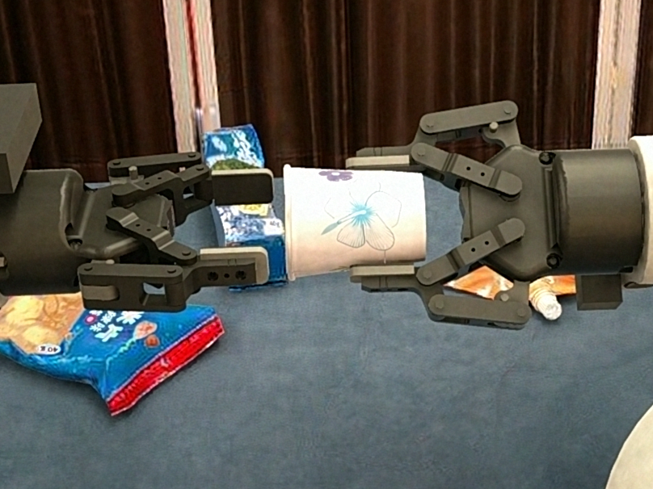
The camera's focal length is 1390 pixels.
Q: how far away is the paper cup at (319, 214) from the spot at pixel (610, 277)
[cm] Just the number.
A: 20.1
Q: Verify: the spot at pixel (632, 361) has smaller depth from the camera than the paper cup at (319, 214). (Y/N)
A: N.
Q: Can you tell how far the spot at pixel (2, 208) is from the camera in cm? Just the number.
A: 80.2
